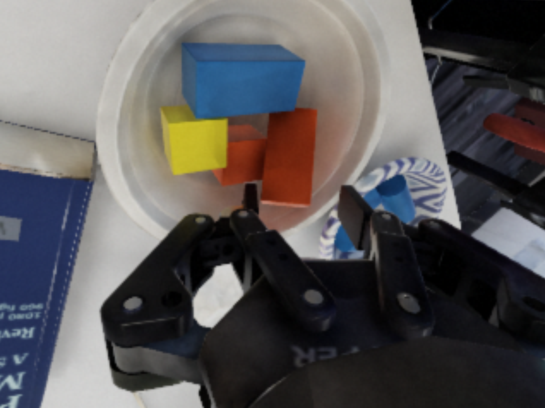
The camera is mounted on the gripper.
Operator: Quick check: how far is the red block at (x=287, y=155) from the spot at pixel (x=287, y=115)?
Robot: 1.0 inches
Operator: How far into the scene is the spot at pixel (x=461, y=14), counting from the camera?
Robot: 12.6 inches
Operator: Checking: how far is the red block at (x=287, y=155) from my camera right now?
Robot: 6.7 inches
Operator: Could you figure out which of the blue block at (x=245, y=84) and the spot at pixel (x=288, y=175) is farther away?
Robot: the spot at pixel (x=288, y=175)
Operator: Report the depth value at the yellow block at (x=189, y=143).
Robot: 5.6 inches
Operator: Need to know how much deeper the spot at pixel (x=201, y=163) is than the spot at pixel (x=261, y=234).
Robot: 1.9 inches
